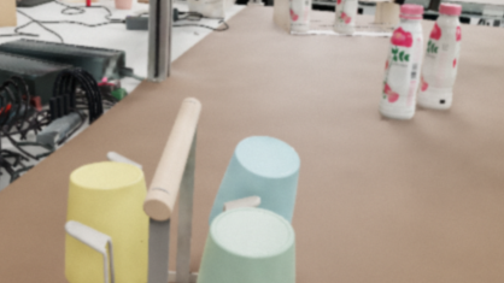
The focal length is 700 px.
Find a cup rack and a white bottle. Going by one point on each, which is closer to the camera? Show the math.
Cup rack: pixel (169, 169), depth ≈ 45.6 cm
White bottle: pixel (445, 24), depth ≈ 130.2 cm
Depths: 45.6 < 130.2
Closer to the camera: cup rack
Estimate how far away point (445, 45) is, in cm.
131.0
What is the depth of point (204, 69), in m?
1.566
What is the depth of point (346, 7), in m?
2.040
